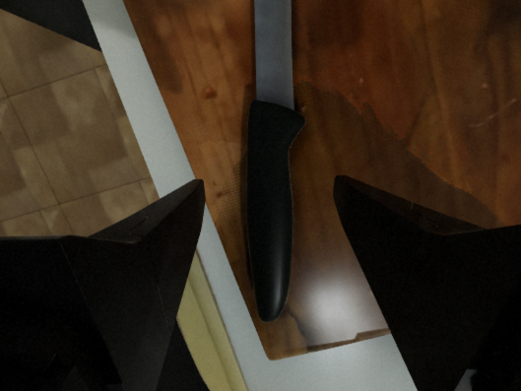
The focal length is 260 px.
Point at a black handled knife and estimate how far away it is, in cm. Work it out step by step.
Position in the image: (270, 293)
Edges: (247, 129), (299, 131)
Apparent size = sqrt((299 - 247)^2 + (131 - 129)^2) = 52 px
True size ≈ 2.9 cm
Distance = focal length * true size / apparent size = 260 * 2.9 / 52 = 14.5 cm
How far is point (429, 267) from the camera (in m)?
0.060
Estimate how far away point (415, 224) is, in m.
0.064
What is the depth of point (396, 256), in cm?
7.2
